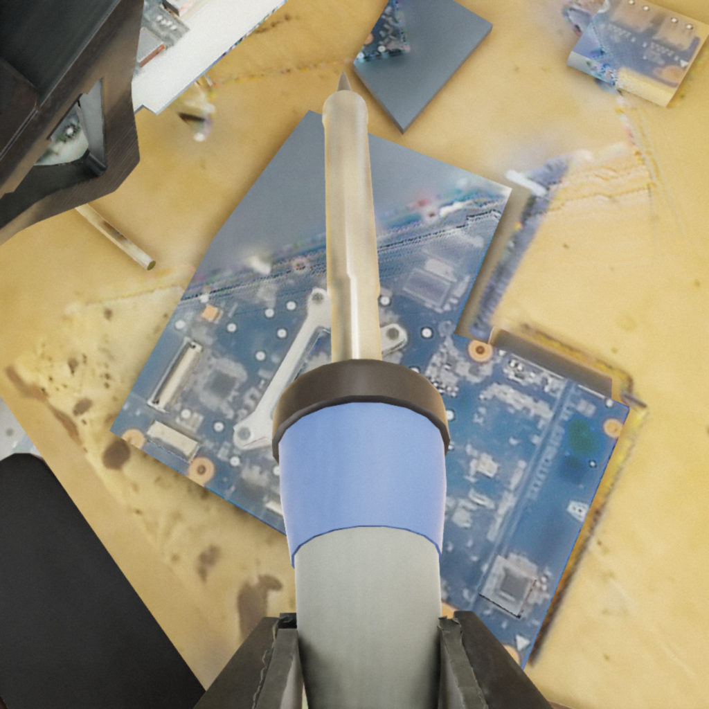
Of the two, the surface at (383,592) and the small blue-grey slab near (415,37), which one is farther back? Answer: small blue-grey slab near (415,37)
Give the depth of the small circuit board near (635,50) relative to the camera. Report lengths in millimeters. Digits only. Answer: 281
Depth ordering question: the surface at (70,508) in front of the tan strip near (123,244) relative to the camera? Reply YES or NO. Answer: NO
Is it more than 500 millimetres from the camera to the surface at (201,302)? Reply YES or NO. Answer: NO
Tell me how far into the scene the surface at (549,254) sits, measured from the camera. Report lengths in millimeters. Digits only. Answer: 266
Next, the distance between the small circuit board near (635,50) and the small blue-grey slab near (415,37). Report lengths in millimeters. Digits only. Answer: 84
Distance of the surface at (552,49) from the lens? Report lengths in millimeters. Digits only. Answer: 291
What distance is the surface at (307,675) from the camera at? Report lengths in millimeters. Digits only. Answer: 86
